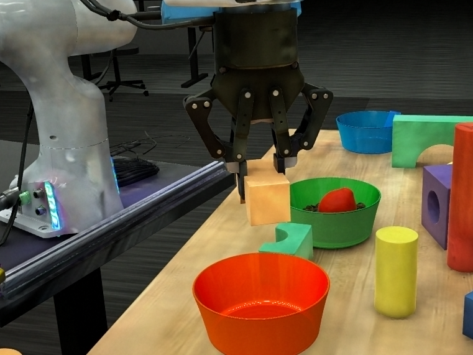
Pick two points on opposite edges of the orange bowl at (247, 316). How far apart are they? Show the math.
Physical span ≈ 10.5 cm
Edges: (197, 303), (324, 303)
Span in the image = 324 - 197 = 127 px
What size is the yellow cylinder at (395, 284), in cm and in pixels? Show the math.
Physical span ≈ 8.3 cm
Edges: (395, 317), (397, 226)
Span in the image = √((397 - 395)² + (317 - 226)²) = 91 px
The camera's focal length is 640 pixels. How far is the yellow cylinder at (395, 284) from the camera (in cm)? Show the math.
Distance = focal length × physical span / span in the image = 640 × 8.3 / 91 = 58.4 cm
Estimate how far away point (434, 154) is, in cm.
105.0
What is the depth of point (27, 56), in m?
0.938
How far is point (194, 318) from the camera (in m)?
0.597
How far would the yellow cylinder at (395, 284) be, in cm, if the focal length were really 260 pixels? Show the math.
Distance = focal length × physical span / span in the image = 260 × 8.3 / 91 = 23.7 cm
